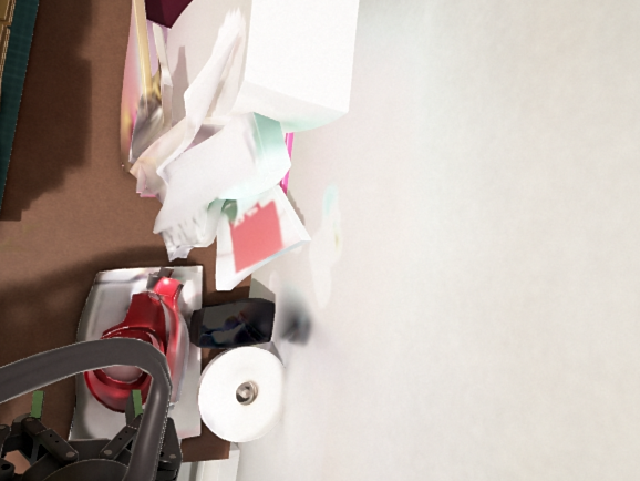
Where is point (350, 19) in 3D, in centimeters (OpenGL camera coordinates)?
(2.6, 20.2, -45.5)

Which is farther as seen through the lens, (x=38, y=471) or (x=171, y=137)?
(x=171, y=137)

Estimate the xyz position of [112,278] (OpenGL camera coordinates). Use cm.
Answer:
(-25.9, -4.6, -65.5)

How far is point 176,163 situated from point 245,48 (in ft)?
0.518

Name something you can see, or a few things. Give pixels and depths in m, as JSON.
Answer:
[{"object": "small black case", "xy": [258, 313], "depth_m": 0.643}, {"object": "white disc", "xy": [231, 362], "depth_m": 0.624}]

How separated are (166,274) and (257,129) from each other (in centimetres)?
26.3

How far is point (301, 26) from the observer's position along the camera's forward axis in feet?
1.421

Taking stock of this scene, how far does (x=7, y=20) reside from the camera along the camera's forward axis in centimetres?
50.4

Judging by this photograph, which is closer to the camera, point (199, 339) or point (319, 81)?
point (319, 81)

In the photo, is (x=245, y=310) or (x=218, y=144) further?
(x=245, y=310)

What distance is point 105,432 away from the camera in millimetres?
646

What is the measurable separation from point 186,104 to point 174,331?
12.47 inches

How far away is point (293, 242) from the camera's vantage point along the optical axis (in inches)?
19.70

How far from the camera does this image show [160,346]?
60.7 cm

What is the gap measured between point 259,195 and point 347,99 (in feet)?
0.453

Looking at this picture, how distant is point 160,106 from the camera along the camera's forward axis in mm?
526

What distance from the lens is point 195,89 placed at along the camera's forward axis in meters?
0.415

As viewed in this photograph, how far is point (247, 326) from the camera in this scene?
63.8 centimetres
